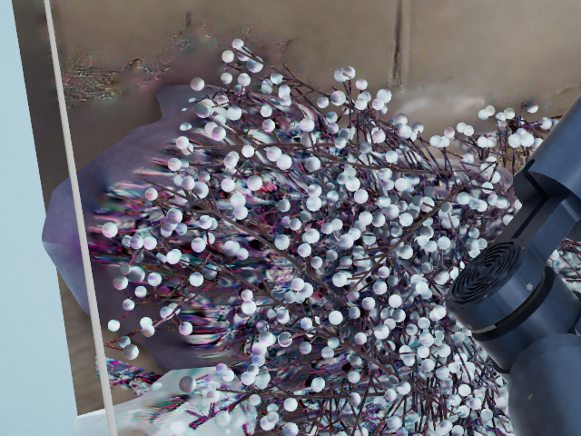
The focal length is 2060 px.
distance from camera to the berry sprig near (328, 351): 1.9 m
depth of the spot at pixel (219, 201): 1.9 m
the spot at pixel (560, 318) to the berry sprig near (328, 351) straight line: 0.5 m
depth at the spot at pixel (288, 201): 1.9 m
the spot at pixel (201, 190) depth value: 1.8 m
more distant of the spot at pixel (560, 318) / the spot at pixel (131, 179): the spot at pixel (131, 179)
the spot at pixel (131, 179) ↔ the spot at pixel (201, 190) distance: 0.1 m
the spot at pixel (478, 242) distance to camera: 2.0 m
